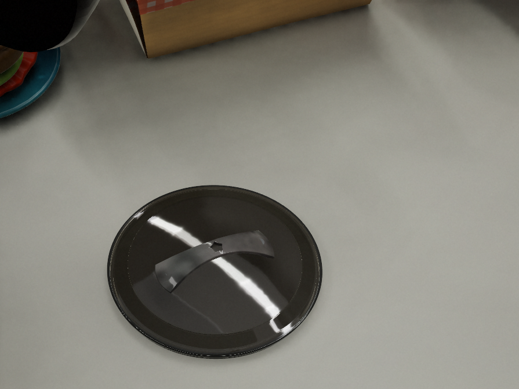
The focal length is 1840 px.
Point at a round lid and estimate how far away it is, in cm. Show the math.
Location: (247, 264)
Edges: (107, 271), (322, 271)
Size in the image = 322 − 107 = 215 px
True size ≈ 11.1 cm
Distance = focal length × true size ÷ size in the image = 1840 × 11.1 ÷ 215 = 95.0 cm
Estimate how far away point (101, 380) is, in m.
0.92
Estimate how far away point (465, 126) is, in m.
1.03
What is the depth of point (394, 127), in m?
1.03
